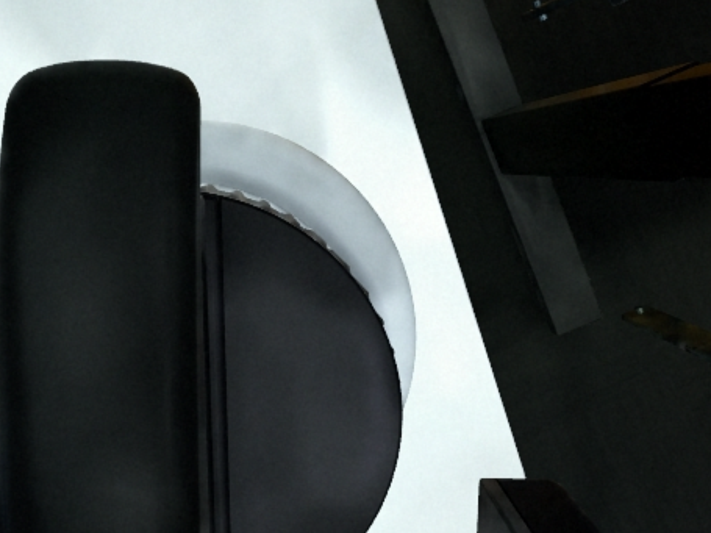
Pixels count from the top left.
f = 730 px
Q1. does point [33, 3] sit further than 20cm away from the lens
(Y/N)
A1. Y

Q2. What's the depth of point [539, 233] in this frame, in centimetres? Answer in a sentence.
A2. Relative to the camera, point [539, 233] sits at a depth of 103.1cm.

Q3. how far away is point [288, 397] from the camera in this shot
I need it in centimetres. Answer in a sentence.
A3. By my estimate, point [288, 397] is 10.6cm from the camera.

